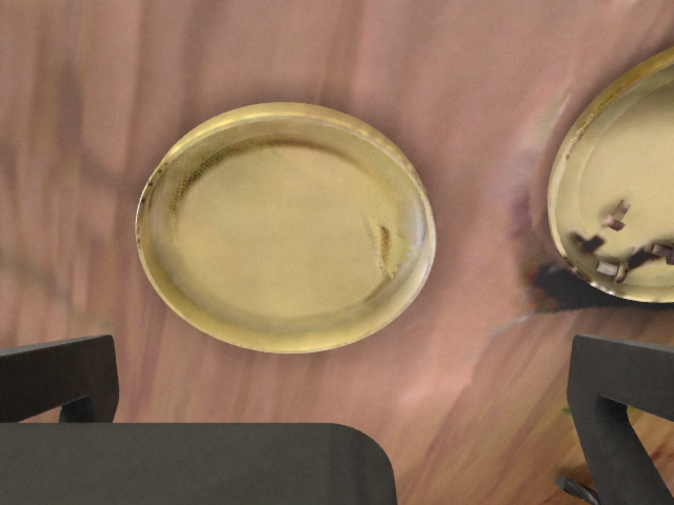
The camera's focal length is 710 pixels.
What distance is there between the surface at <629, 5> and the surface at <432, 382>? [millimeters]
115

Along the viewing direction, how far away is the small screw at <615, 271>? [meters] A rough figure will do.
0.18

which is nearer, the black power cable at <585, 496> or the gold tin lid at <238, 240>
gold tin lid

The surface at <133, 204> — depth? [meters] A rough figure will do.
0.17

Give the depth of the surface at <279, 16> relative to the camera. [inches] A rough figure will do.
6

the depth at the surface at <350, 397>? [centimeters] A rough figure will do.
21

